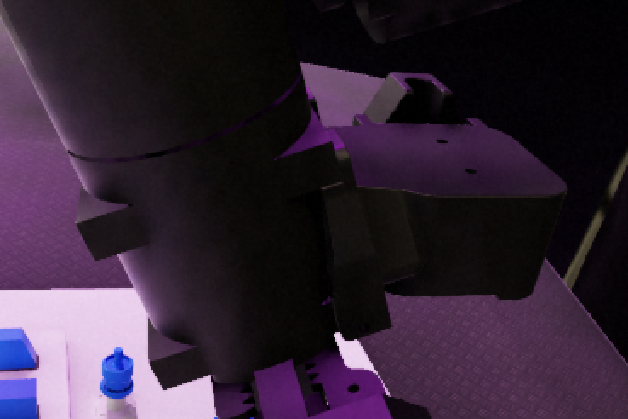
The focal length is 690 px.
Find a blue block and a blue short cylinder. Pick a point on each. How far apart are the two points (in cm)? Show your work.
Blue block: pixel (22, 355), depth: about 31.2 cm
Blue short cylinder: pixel (123, 373), depth: about 30.1 cm
Difference in the image plane: about 4.9 cm
Depth difference = 31.2 - 30.1 = 1.1 cm
Straight-line distance = sqrt(difference in the image plane^2 + depth difference^2) = sqrt(4.9^2 + 1.1^2) = 5.0 cm
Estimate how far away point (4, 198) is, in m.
0.479
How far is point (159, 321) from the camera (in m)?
0.172
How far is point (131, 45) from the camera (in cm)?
12.4
